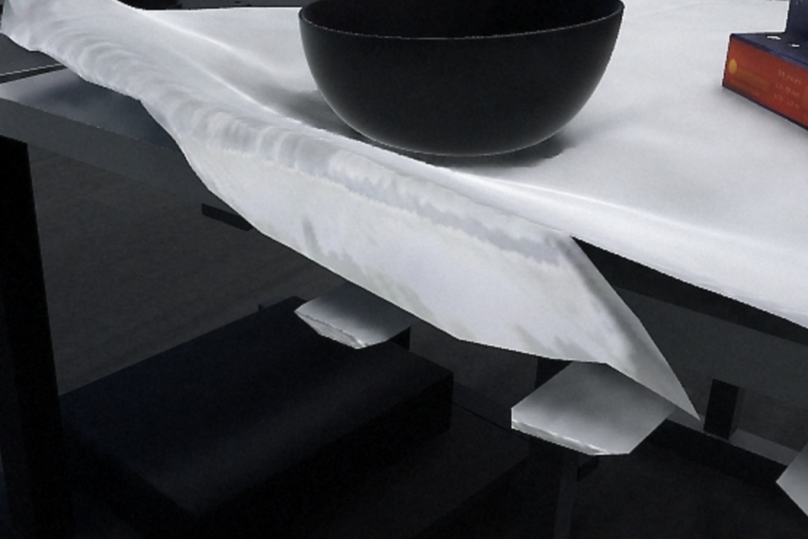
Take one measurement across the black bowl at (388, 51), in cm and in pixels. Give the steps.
Physical size ≈ 14.7 cm
Edges: (309, 68), (606, 68)
Size in the image = 606 - 309 = 297 px
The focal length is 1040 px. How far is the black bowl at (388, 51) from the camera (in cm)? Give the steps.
Depth = focal length * physical size / size in the image = 1040 * 14.7 / 297 = 51.5 cm
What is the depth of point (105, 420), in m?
1.509
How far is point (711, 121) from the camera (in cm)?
60.3
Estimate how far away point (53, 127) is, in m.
0.609
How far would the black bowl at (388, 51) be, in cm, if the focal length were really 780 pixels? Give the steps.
Depth = focal length * physical size / size in the image = 780 * 14.7 / 297 = 38.6 cm
